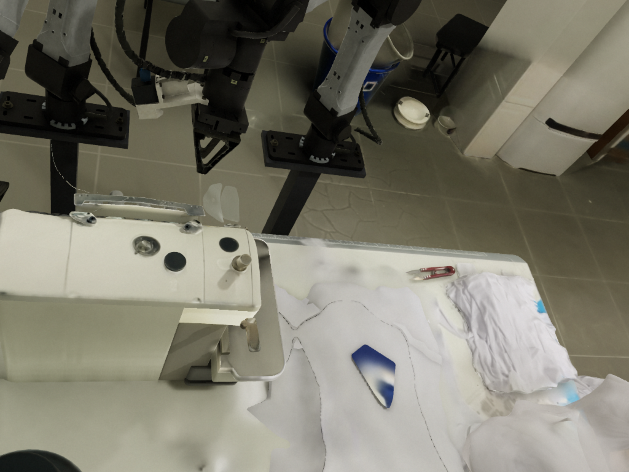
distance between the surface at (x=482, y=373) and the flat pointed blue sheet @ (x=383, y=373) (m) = 0.206
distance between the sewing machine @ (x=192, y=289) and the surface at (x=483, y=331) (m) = 0.603
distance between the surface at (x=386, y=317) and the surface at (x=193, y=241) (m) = 0.430
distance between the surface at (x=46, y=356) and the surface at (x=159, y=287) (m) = 0.190
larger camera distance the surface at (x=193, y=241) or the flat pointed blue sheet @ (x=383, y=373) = flat pointed blue sheet @ (x=383, y=373)
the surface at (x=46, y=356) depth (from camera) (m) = 0.703
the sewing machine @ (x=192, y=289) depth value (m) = 0.647
